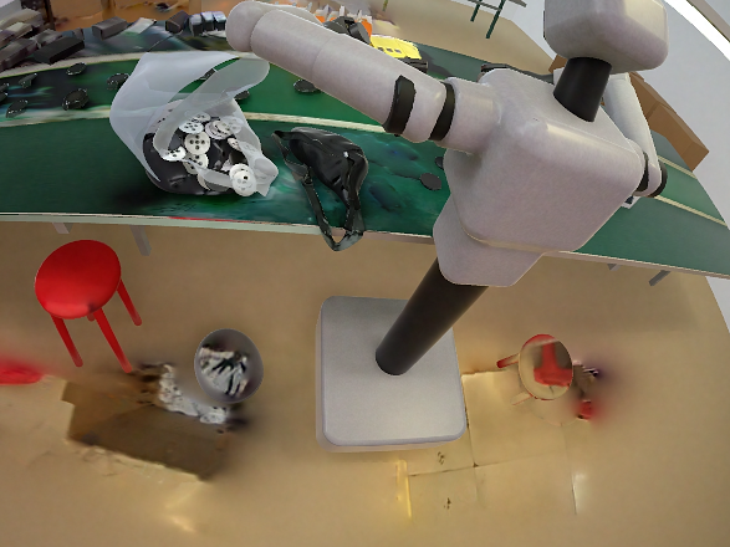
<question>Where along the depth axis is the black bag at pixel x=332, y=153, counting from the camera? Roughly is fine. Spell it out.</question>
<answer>eighty-eight centimetres</answer>
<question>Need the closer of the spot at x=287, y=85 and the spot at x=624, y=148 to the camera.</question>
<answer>the spot at x=624, y=148</answer>
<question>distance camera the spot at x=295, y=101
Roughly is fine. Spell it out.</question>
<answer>one hundred nine centimetres</answer>
